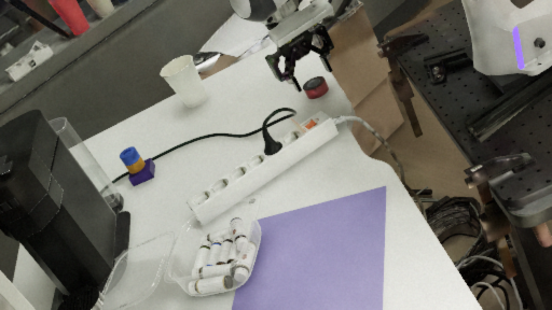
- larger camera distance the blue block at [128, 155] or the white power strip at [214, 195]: The blue block
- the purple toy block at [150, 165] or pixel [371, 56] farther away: Pixel [371, 56]
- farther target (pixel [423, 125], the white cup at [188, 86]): Pixel [423, 125]
